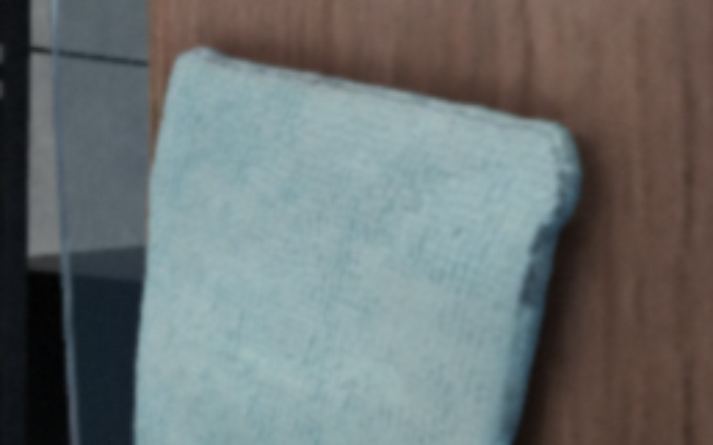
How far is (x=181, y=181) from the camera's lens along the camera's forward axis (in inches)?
8.26

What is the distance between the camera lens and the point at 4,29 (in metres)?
0.32

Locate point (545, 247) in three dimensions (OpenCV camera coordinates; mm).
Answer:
(34, 4, 157)

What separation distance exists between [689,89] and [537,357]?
5.7 centimetres

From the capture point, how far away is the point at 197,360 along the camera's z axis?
209 millimetres

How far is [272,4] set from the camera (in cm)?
20.3

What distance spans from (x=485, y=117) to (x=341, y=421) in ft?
0.23

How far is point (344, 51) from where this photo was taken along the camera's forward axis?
19.1 centimetres

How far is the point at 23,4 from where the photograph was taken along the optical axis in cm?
32.7

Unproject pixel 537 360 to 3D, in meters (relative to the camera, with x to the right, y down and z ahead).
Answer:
(0.034, 0.026, 0.169)

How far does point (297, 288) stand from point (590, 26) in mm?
80

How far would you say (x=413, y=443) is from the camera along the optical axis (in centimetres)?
17.5

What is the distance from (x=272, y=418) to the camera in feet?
0.64

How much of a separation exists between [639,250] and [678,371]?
2.2cm

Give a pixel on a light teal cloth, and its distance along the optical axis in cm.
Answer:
[297, 305], 19.0 cm
